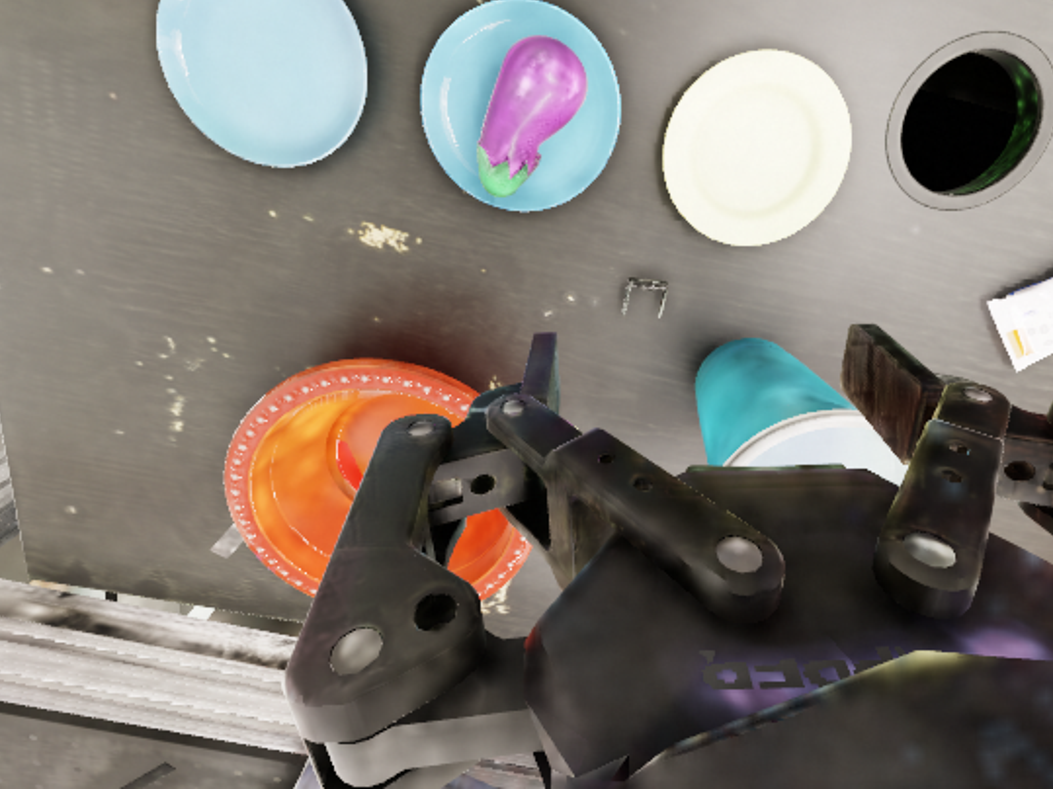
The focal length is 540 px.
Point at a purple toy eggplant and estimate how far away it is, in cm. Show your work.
Location: (512, 118)
Endpoints: (505, 196), (557, 39)
Size in the image = √((557 − 505)² + (196 − 39)²) = 165 px
Actual size ≈ 7.6 cm
Distance = focal length × actual size ÷ size in the image = 540 × 7.6 ÷ 165 = 24.9 cm
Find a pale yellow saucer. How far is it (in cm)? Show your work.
Location: (741, 129)
Endpoints: (693, 83), (820, 210)
Size in the image = √((820 − 693)² + (210 − 83)²) = 180 px
Actual size ≈ 9.5 cm
Distance = focal length × actual size ÷ size in the image = 540 × 9.5 ÷ 180 = 28.5 cm
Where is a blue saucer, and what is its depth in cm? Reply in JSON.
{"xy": [225, 40], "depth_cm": 26.4}
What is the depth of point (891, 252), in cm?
30.7
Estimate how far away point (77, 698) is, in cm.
35.2
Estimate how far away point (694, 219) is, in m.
0.292
